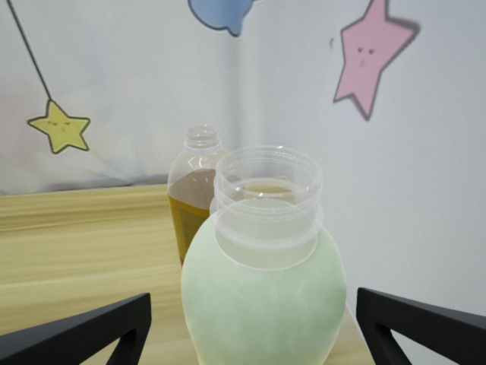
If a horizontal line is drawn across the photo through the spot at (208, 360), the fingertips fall above it.
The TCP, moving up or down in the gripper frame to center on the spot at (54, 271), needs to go 7.3 cm down.
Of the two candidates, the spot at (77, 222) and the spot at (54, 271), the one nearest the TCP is the spot at (54, 271).
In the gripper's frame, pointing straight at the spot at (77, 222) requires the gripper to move down.
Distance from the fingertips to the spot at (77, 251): 29.9 cm.
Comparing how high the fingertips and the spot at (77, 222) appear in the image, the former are lower.
